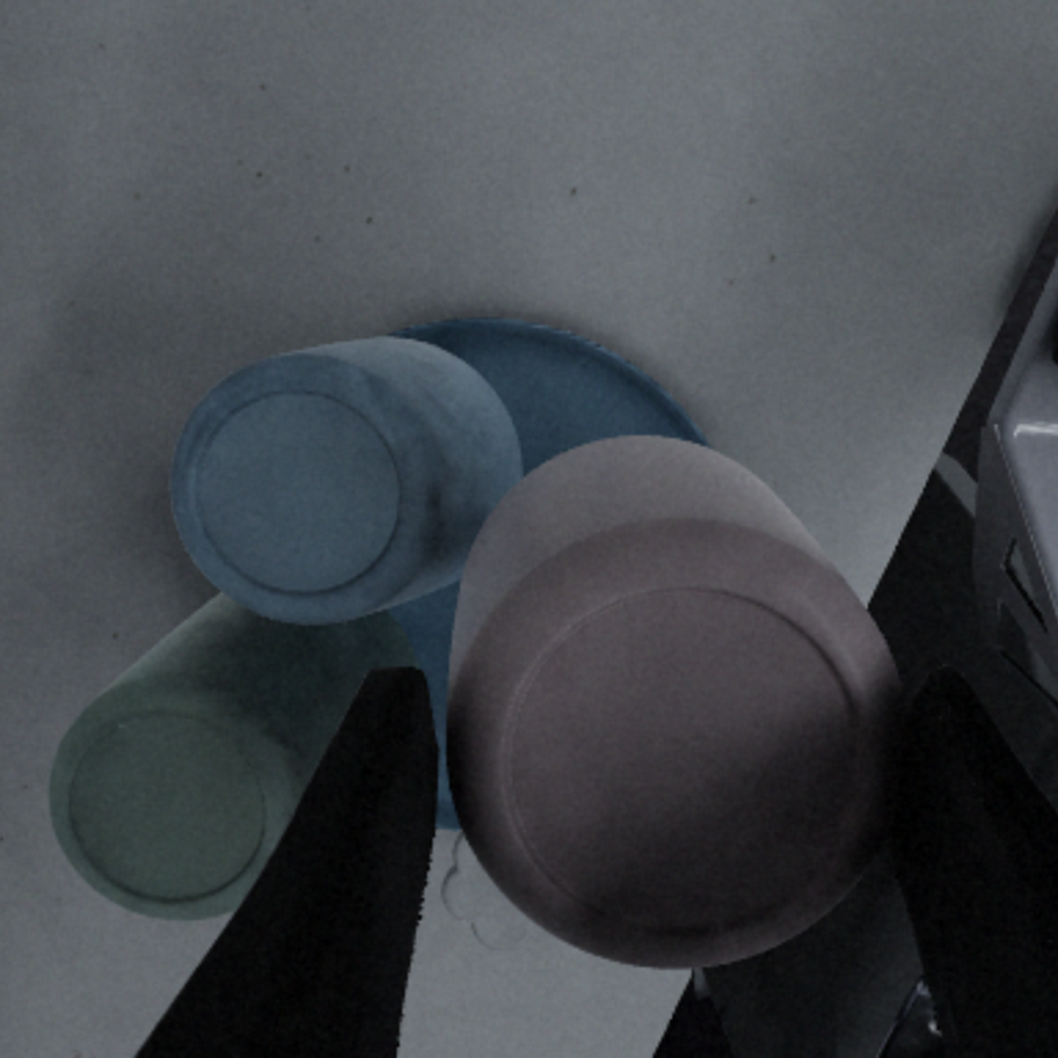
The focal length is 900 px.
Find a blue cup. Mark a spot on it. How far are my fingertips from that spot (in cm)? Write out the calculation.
Where the fingertips would meet: pixel (677, 712), depth ≈ 11.1 cm
Blue cup: pixel (271, 444), depth ≈ 18.2 cm
Ahead = object depth − fingertip depth = 18.2 − 11.1 = 7.1 cm
Right of the fingertips ≈ -7.7 cm
Down from the fingertips ≈ -3.9 cm
Straight-line distance = √(ahead² + right² + down²) = √(7.1² + (-7.7)² + (-3.9)²) = 11.2 cm
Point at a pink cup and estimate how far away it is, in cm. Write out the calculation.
Position in the image: (668, 794)
Edges: (449, 687), (903, 720)
Apparent size = √((903 − 449)² + (720 − 687)²) = 455 px
True size ≈ 5.3 cm
Depth = focal length × true size ÷ apparent size = 900 × 5.3 ÷ 455 = 10.5 cm
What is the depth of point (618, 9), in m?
0.301
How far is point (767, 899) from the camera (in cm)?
10.8
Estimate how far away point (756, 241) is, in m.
0.311
